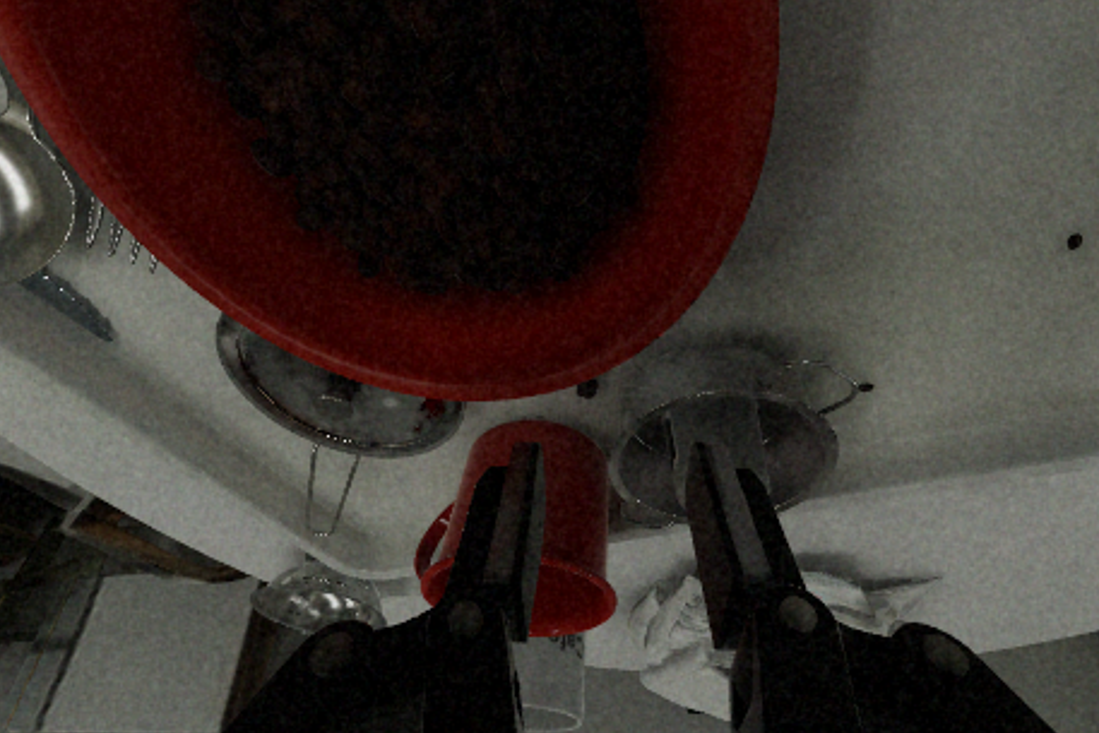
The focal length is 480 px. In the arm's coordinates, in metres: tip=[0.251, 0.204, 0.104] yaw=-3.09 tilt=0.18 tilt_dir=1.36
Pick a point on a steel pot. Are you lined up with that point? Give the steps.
Steel pot: pixel (710, 373)
Spot straight below the gripper: (615, 356)
Gap right in the image ~ 0.040 m
Gap up in the image ~ -0.034 m
Image right, in the arm's axes = (cos(yaw), sin(yaw)) = (cos(-3.09), sin(-3.09)) = (-0.999, -0.052)
Image up, in the arm's axes = (-sin(yaw), cos(yaw)) = (0.052, -0.999)
Move = gap right * image right + gap up * image up = 0.040 * (-0.999, -0.052) + (-0.034) * (0.052, -0.999) = (-0.042, 0.032) m
New position = tip + move = (0.251, 0.204) + (-0.042, 0.032) = (0.209, 0.236) m
Distance to move = sqrt((-0.042)**2 + 0.032**2) = 0.053 m
Lined up (within 0.02 m)? 0.053 >= 0.02, so no
